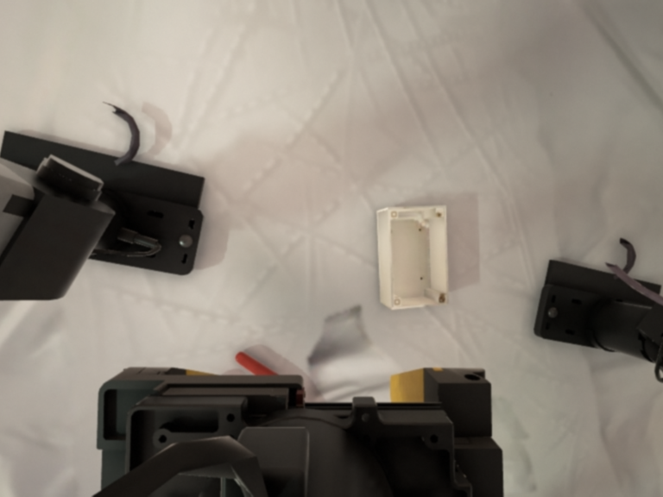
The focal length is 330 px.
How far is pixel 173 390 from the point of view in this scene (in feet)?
0.35

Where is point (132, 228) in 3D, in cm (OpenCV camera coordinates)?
(-19.4, -2.0, 31.8)

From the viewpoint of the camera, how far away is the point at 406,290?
0.40 meters

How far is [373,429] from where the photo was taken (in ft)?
0.32

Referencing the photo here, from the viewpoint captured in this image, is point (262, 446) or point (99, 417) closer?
point (262, 446)

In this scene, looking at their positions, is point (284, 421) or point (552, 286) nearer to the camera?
point (284, 421)

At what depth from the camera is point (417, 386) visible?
14.9cm

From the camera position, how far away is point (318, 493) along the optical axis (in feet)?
0.22

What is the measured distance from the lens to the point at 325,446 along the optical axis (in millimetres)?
85

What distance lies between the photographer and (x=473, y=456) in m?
0.12

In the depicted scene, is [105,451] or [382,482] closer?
[382,482]

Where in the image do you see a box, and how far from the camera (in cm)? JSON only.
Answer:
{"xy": [425, 232], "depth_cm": 40.0}

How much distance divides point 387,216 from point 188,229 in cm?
20.6

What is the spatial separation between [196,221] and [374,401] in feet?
0.93

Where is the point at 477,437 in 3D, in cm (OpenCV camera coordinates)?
(5.4, 7.0, 12.4)

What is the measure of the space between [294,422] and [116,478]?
74 mm

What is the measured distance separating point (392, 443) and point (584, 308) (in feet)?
1.49

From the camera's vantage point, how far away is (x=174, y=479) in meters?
0.10
